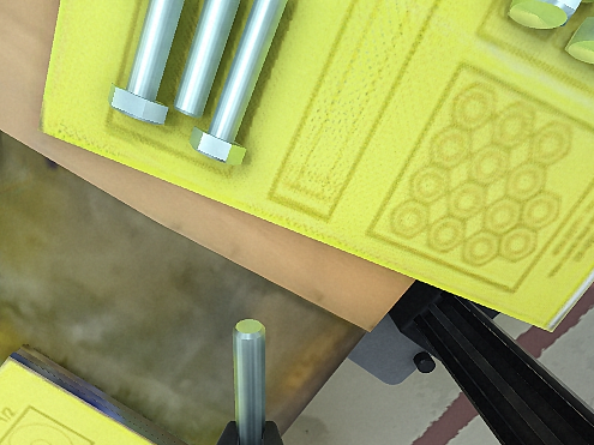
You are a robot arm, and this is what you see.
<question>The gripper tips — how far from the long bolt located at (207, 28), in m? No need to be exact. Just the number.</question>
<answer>0.12</answer>
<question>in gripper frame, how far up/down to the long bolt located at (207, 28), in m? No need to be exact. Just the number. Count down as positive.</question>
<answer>-0.11</answer>
